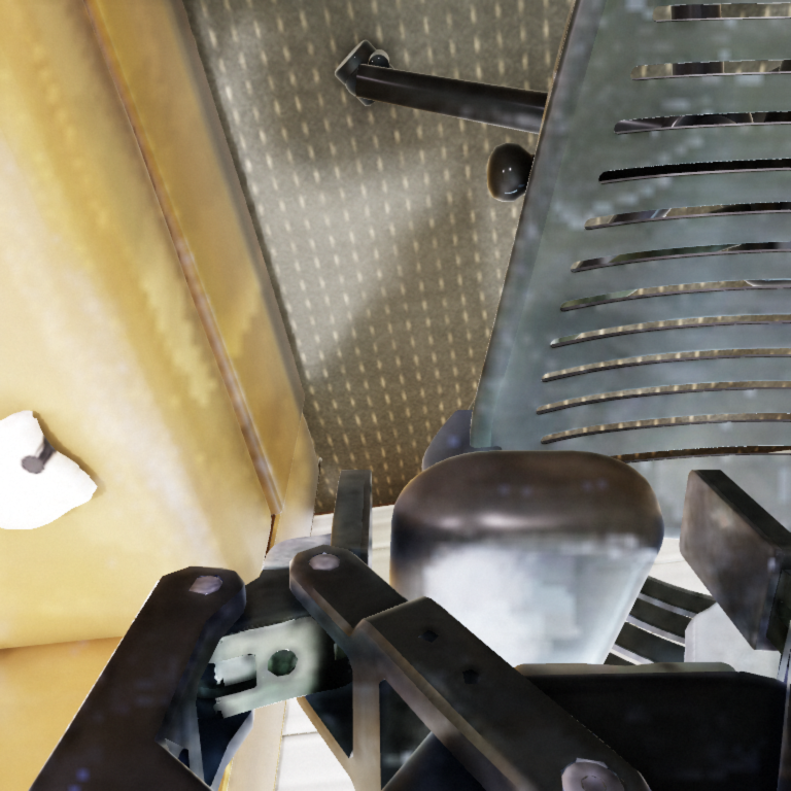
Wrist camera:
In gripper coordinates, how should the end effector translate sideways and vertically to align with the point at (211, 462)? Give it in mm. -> 173 left and 154 down
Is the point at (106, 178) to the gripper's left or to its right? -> left
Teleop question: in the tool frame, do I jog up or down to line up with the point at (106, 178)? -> up
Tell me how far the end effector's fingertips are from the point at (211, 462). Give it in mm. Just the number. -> 444
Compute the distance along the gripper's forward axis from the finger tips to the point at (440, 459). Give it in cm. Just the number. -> 25.9
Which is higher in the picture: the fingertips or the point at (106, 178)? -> the point at (106, 178)
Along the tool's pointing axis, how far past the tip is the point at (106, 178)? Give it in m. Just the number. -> 0.331
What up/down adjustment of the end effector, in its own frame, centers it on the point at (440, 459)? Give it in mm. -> 101 down
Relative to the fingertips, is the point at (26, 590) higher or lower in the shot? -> lower
